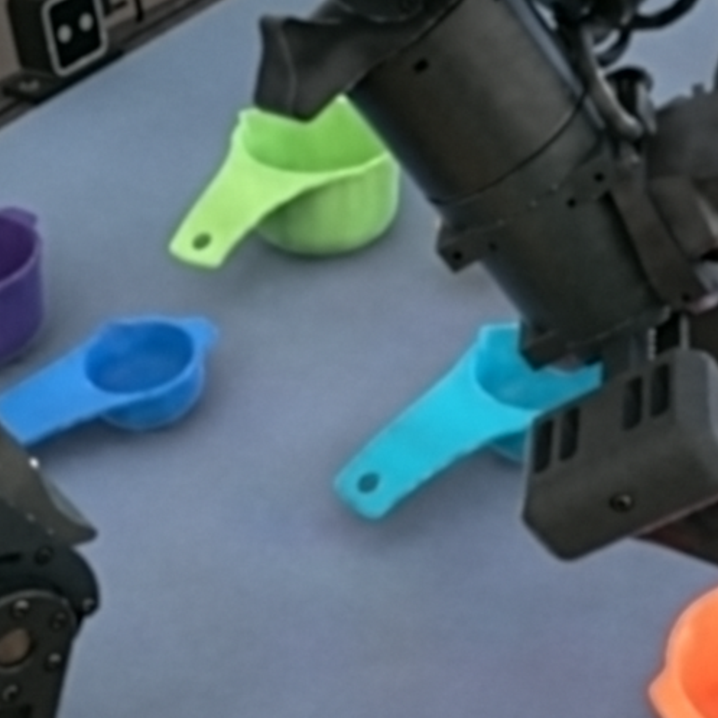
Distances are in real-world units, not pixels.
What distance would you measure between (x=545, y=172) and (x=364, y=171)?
353mm

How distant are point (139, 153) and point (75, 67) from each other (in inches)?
3.59

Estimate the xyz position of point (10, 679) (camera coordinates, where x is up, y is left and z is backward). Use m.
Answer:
(-0.081, 0.088, -0.452)

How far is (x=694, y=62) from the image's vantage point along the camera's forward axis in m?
1.02

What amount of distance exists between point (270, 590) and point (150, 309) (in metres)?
0.20

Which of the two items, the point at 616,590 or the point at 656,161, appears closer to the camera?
the point at 656,161

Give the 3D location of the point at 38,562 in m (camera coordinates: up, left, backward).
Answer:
(-0.051, 0.080, -0.449)

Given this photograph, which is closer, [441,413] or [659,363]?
[659,363]

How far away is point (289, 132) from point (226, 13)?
0.731 ft

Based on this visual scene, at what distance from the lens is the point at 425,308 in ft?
2.71

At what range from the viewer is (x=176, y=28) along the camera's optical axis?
1.08m

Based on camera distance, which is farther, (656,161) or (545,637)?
(545,637)

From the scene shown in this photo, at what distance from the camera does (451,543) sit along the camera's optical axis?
0.69 metres

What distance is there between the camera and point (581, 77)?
48.6cm

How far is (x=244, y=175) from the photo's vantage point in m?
0.83

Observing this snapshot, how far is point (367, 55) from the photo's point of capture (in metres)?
0.47

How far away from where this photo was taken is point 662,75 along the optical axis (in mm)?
1008

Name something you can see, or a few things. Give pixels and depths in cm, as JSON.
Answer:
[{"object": "blue measuring cup", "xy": [129, 390], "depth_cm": 77.5}]
